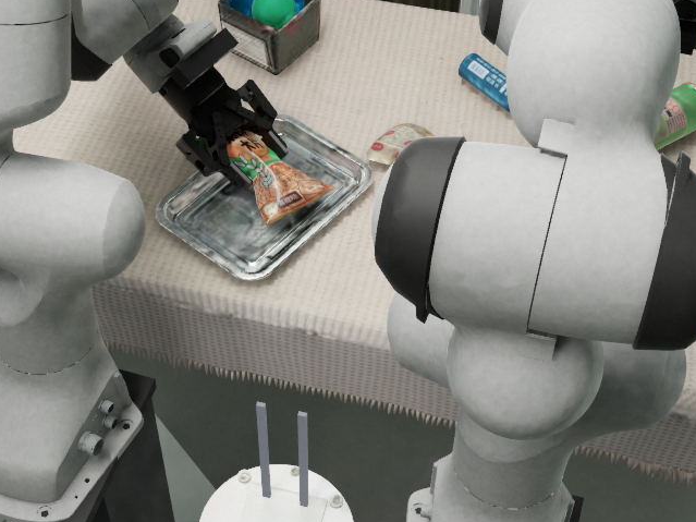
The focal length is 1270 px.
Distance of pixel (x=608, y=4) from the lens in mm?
780 millimeters
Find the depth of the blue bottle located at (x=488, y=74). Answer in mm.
1762 millimeters
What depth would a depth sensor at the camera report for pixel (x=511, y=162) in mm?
756 millimeters
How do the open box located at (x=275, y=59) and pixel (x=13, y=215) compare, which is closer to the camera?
pixel (x=13, y=215)
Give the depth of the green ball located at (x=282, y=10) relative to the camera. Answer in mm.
1744 millimeters
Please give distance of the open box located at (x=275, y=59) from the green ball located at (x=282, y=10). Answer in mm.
75 millimeters
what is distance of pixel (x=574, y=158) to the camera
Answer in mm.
758 millimeters
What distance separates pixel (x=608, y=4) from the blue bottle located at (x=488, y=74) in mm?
989 millimeters
